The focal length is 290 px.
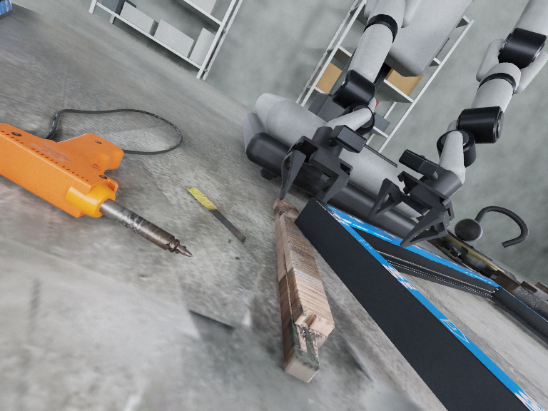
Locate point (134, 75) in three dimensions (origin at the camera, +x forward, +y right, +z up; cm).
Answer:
(97.2, -46.9, 43.6)

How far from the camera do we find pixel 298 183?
25.27 inches

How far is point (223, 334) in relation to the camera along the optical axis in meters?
0.216

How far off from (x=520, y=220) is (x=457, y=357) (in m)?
1.688

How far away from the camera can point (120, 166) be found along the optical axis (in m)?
0.357

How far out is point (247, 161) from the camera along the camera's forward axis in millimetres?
781

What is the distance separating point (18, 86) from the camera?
39.6 cm

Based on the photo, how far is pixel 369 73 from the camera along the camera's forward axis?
53.1cm

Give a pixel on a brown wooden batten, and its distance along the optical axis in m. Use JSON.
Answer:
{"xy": [300, 317], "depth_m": 0.241}

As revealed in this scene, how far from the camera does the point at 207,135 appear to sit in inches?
30.76

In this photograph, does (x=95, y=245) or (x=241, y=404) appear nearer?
(x=241, y=404)

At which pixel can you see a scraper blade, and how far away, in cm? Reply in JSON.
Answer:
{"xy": [237, 233], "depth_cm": 36.7}

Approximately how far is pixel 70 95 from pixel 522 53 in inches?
34.78

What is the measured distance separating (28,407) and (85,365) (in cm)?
2.6

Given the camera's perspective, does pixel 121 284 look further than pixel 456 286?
No

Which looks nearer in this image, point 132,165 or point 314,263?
point 314,263

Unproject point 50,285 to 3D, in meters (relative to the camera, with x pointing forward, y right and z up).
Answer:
(0.175, -0.135, -0.049)

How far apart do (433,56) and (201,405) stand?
0.875m

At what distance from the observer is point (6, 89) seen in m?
0.370
